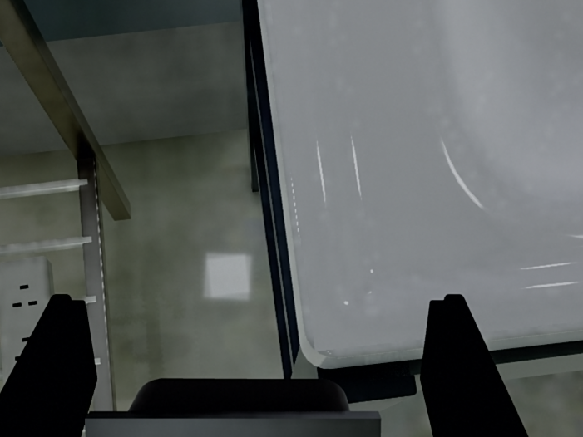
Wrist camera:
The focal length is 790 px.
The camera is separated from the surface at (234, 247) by 111.1 cm.
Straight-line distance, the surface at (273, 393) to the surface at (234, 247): 103.0 cm.
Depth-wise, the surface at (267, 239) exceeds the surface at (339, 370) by 58.3 cm.
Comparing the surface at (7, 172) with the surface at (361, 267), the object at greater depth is the surface at (7, 172).
